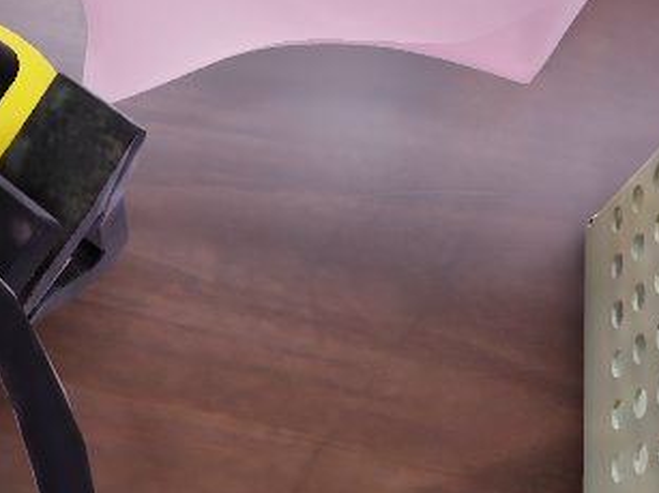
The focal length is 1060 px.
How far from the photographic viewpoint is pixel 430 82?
0.350 metres

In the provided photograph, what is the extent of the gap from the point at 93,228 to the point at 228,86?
0.111 metres

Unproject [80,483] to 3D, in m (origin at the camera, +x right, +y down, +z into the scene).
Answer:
(-0.029, 0.028, 0.123)

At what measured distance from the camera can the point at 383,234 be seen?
0.329 meters

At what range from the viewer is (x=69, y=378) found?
29.4cm

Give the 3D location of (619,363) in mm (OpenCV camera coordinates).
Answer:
(90, 36, 330)

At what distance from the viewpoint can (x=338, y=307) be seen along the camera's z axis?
1.045 ft

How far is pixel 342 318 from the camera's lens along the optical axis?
0.318 metres

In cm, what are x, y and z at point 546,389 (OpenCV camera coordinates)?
(6.6, 4.4, 32.5)

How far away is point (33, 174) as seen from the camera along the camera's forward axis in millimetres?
192

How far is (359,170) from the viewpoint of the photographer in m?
0.334

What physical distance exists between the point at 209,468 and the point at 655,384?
122 millimetres

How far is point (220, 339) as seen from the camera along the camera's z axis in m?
0.307

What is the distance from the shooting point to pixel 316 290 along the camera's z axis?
31.9 centimetres

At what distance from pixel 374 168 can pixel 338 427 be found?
0.083 metres

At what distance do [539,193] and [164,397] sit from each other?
138 millimetres

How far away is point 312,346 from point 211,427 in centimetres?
3.8
